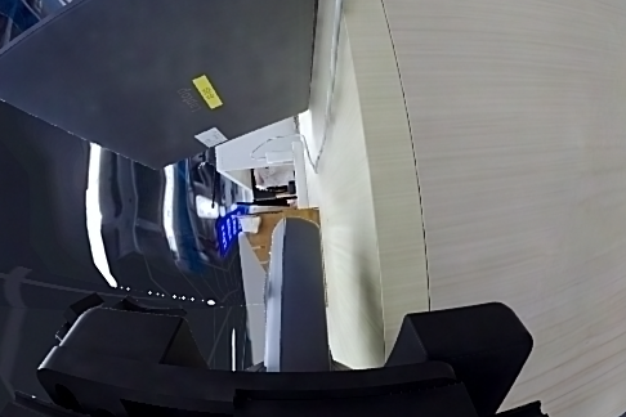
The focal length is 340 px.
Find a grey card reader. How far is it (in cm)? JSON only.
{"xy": [300, 317], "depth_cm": 14.1}
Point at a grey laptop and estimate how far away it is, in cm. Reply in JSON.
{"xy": [219, 35], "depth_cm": 24.3}
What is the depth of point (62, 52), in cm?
17.9
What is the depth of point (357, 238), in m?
0.213
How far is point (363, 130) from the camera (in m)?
0.168
